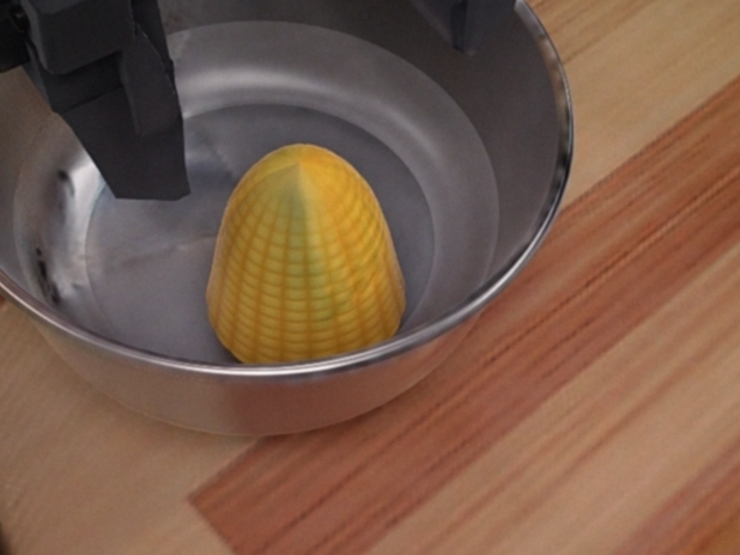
### Let me know the depth of the yellow corn seen at (286, 280). (Unit: cm) Digits only.
23.7

### Give the depth of the spot at pixel (242, 333) relative to the camera. (Unit: cm) Digits only.
25.2

### Can you tell how far the spot at pixel (371, 153) is from the camera in cm? Digits only.
28.7

### Calculate the distance from the yellow corn seen at (286, 280) to the spot at pixel (371, 153). (Unit: cm) Digits only.
5.9

### I'd like to know the distance between the spot at pixel (660, 279) and the spot at pixel (480, 530). (Unit: cm) Digits only.
6.9

